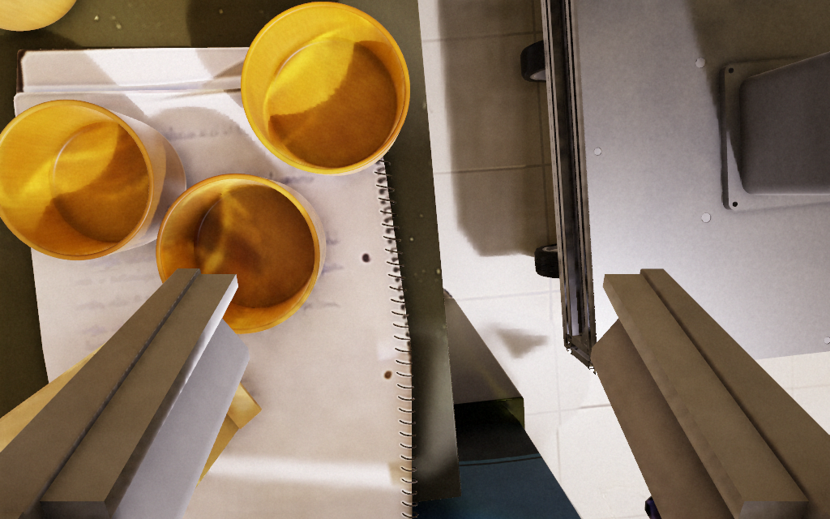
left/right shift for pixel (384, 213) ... left 21 millimeters
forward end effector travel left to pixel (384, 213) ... 227 millimeters
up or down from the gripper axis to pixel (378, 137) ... down
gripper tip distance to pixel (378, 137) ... 233 millimeters
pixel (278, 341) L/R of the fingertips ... left
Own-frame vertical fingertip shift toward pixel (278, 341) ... down
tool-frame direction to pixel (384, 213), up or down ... down
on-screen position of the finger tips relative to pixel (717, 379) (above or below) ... above
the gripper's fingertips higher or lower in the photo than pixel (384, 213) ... lower
